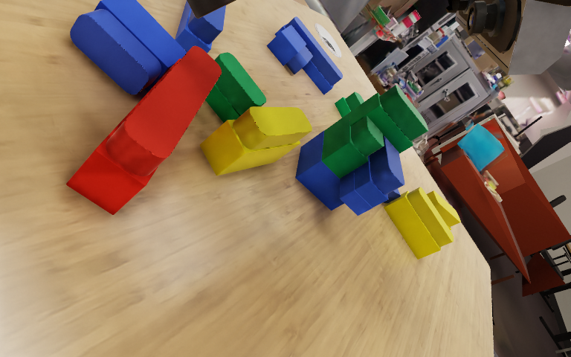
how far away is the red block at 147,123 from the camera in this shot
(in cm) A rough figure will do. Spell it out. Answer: Nineteen centimetres.
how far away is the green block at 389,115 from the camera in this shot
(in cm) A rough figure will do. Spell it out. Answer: Thirty-seven centimetres.
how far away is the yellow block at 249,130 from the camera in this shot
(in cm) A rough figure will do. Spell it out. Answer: Twenty-eight centimetres.
